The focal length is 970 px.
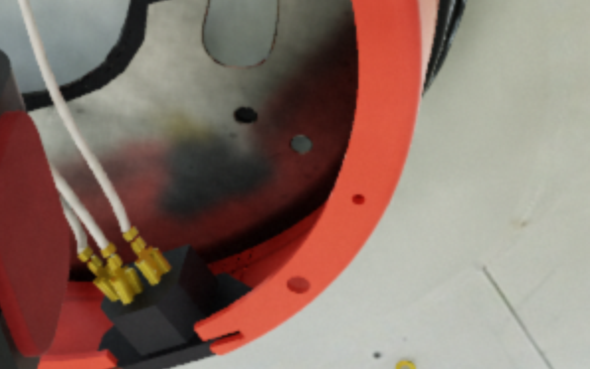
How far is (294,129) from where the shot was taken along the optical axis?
0.845 ft

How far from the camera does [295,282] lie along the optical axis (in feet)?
0.829

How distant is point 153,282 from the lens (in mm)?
252

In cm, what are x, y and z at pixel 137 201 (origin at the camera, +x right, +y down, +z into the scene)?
(-4.4, 0.5, 28.2)

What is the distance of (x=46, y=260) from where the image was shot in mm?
161

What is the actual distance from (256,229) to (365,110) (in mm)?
93

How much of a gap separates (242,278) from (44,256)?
0.126 meters

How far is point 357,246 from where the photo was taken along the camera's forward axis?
0.224 m

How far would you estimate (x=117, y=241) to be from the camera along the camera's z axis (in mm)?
293

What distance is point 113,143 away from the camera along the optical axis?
0.269m

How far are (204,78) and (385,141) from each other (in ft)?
0.212

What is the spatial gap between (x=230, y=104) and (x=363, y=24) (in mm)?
75

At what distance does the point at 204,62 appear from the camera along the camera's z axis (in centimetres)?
24.6

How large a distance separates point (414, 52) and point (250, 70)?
2.61 inches

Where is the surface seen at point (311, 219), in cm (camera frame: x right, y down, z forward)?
(0.5, 1.0, 27.4)

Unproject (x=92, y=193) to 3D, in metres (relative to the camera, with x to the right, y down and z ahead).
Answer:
(-0.057, 0.002, 0.282)

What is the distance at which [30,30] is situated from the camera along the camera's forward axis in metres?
0.239
